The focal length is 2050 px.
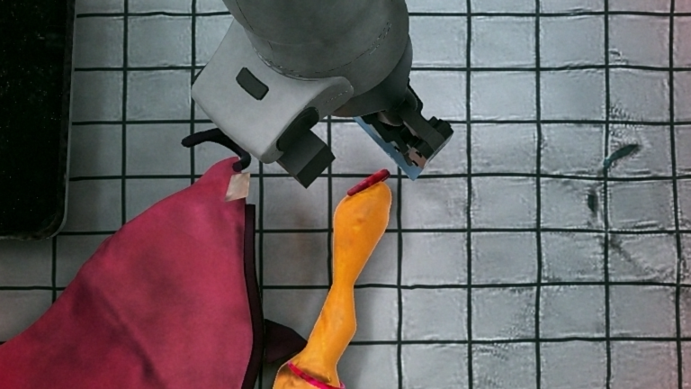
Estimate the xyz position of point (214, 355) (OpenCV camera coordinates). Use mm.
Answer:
(-88, 108, 1373)

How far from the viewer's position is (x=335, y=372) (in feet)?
4.507

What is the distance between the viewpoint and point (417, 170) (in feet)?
4.439

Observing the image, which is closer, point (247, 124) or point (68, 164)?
point (247, 124)

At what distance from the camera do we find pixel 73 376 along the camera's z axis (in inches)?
54.73

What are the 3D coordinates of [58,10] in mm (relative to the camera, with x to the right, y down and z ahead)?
(-200, -128, 1429)

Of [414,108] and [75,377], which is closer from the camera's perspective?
[414,108]

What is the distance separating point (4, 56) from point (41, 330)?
19.4cm

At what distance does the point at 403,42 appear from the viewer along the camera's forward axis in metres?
1.167

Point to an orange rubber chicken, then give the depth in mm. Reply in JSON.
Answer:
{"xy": [338, 313], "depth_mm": 1376}

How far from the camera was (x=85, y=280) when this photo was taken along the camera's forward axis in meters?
1.372

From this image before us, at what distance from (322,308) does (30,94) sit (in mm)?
253

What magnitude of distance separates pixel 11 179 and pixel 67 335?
116 mm

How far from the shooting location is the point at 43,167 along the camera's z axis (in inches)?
55.77

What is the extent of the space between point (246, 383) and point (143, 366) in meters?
0.071

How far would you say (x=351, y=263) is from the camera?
137.8 centimetres

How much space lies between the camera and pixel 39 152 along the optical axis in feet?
4.652

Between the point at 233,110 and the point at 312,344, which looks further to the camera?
the point at 312,344
